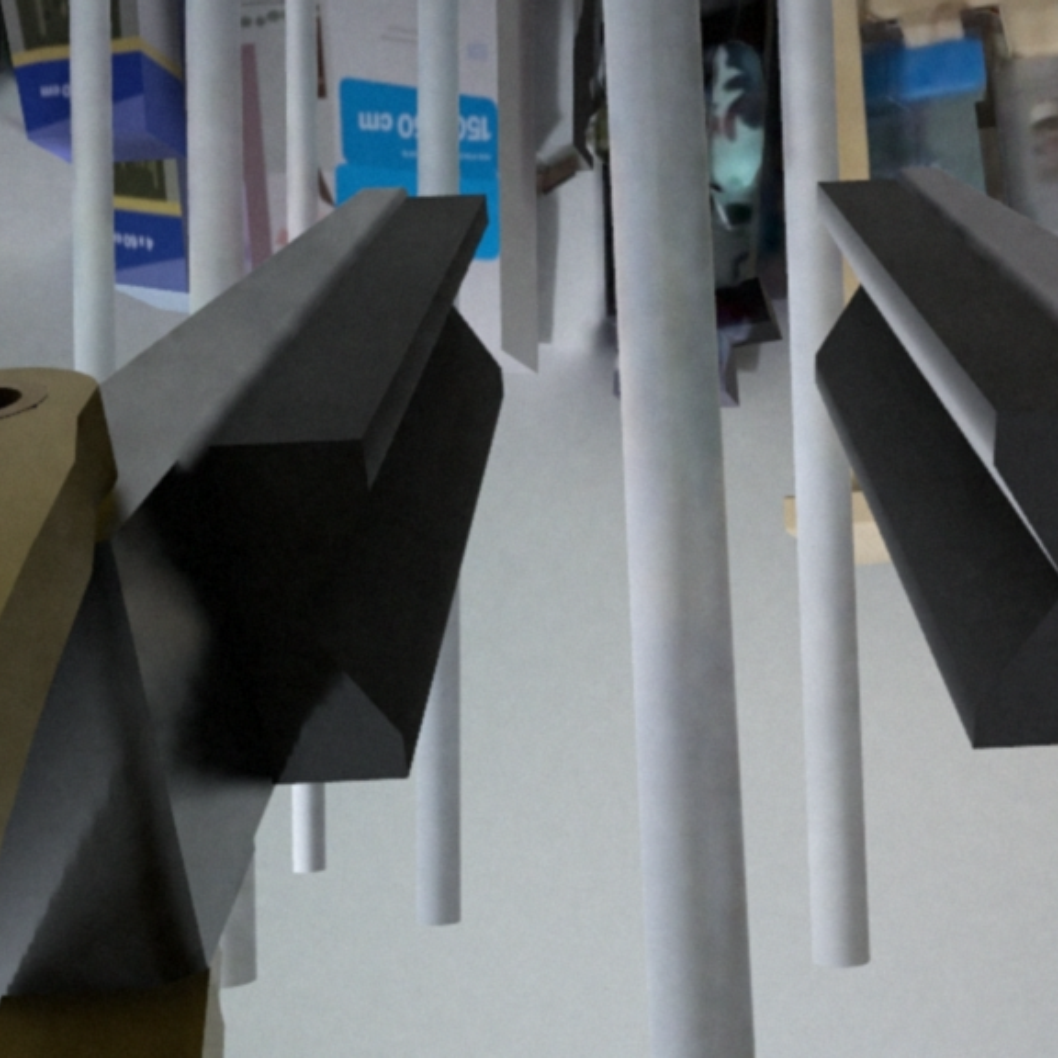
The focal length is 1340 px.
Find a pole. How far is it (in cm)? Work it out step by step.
Location: (682, 278)
Endpoints: (626, 531), (727, 526)
Span in the image = sqrt((727 - 626)**2 + (531 - 526)**2) = 101 px
True span ~ 1.2 cm
Distance from the camera = focal length * true span / span in the image = 1340 * 1.2 / 101 = 15.9 cm
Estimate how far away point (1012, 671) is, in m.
0.073
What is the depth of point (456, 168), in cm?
38.4
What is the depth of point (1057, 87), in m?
1.243
